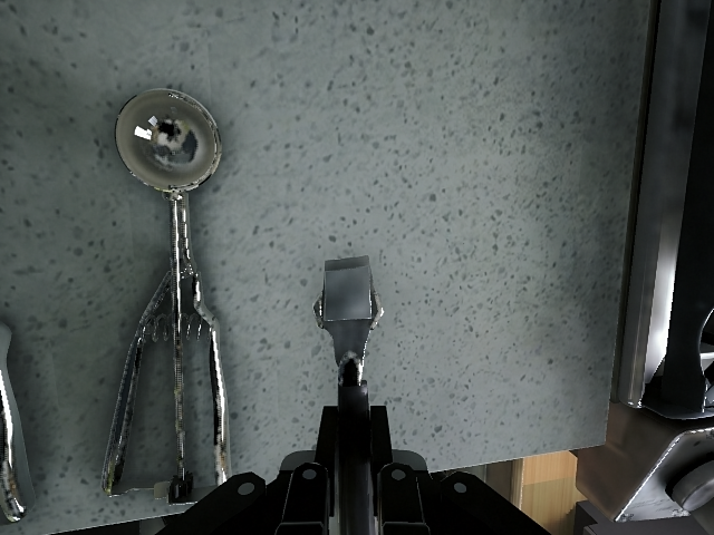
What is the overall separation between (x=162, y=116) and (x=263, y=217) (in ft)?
0.210

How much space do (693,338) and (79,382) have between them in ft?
1.131

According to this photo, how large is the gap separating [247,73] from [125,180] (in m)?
0.080

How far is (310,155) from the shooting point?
0.189m

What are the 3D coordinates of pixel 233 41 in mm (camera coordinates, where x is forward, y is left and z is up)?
(175, 61, 111)

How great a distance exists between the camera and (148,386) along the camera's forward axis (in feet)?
0.621

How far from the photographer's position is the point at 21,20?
157mm

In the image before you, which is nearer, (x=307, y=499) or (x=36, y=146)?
(x=307, y=499)

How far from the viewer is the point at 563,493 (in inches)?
56.72

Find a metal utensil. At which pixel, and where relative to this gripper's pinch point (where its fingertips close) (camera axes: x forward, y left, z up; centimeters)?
[160,144], offset (1.0, 9.2, 12.9)

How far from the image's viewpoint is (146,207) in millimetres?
177

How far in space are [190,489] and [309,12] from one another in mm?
257

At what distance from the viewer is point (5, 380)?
0.164m

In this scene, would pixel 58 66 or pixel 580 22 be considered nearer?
pixel 58 66

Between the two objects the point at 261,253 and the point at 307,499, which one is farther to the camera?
the point at 261,253

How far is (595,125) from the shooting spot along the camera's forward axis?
0.222 m

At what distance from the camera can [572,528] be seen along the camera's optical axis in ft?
4.849

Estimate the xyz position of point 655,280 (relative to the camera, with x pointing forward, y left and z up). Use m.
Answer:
(0.228, -0.191, -0.008)
